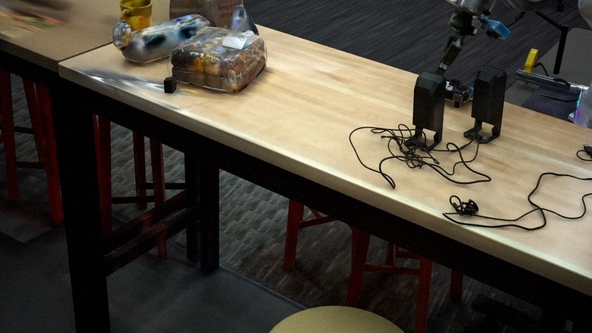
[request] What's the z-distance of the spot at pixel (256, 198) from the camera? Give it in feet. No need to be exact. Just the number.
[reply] 12
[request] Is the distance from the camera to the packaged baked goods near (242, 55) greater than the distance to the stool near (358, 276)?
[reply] No.
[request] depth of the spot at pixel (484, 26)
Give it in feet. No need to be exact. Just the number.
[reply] 7
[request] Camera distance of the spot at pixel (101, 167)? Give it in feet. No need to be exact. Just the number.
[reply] 10
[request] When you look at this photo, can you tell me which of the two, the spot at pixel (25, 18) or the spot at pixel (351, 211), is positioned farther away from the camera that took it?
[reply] spot at pixel (25, 18)
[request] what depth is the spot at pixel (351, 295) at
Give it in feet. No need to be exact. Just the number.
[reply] 10
